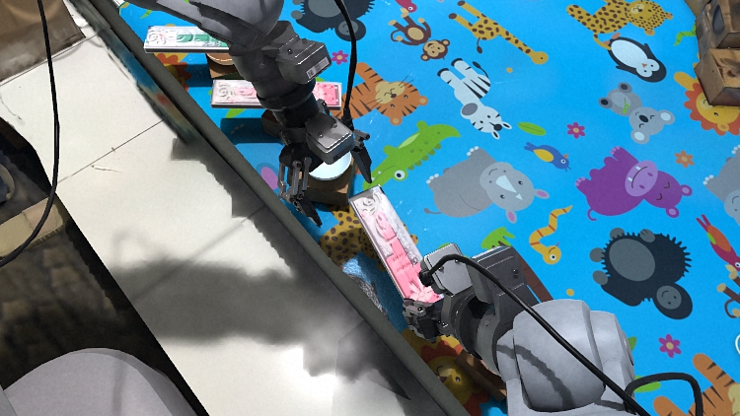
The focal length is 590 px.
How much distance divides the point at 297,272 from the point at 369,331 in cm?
18.0

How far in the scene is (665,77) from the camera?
42.92 inches

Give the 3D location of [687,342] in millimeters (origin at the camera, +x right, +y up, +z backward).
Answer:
(464, -197, -867)

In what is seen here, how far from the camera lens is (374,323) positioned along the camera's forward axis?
105.1 centimetres

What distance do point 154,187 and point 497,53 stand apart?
0.73m

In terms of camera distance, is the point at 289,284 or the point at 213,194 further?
the point at 213,194

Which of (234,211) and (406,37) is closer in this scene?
(406,37)

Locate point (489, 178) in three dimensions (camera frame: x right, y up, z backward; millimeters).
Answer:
(199, 48, -983)

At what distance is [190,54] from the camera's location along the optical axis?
1.08m

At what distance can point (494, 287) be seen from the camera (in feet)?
1.69

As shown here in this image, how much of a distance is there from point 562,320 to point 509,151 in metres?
0.60

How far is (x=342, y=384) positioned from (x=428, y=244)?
314 millimetres

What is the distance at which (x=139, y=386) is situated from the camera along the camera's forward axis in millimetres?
1003

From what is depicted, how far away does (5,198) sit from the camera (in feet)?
4.63

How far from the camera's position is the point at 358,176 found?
977 mm

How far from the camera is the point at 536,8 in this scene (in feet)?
3.81

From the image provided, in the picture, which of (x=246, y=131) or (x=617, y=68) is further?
(x=617, y=68)
